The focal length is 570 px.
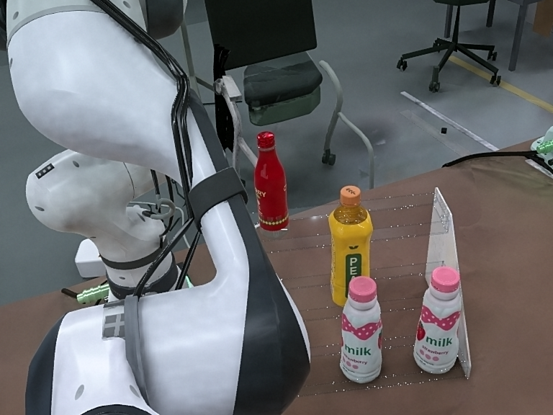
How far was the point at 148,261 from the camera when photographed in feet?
2.998

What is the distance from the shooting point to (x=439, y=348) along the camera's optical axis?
35.02 inches

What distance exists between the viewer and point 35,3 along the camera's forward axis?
1.380 feet

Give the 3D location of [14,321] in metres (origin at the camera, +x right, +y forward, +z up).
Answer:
(-0.507, 1.104, -0.221)

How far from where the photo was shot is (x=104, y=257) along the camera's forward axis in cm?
91.2

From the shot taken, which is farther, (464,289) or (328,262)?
(328,262)

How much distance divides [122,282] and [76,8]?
0.591 m

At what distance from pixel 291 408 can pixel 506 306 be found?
44.0cm

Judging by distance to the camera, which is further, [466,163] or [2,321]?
[466,163]

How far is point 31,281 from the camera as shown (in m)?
2.254

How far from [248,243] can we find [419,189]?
100.9cm

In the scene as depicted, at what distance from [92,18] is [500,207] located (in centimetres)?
106.4

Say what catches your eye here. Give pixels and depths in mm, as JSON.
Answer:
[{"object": "white bottle", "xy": [436, 354], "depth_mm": 898}, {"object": "yellow drink bottle", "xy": [354, 242], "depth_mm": 852}, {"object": "red soda bottle", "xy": [270, 224], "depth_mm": 932}]

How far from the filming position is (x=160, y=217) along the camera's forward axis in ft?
2.568

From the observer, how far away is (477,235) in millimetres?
1197

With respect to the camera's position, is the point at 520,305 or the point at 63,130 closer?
the point at 63,130

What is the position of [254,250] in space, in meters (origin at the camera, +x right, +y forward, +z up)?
(-0.015, 0.399, -0.030)

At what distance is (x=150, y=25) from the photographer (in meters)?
0.573
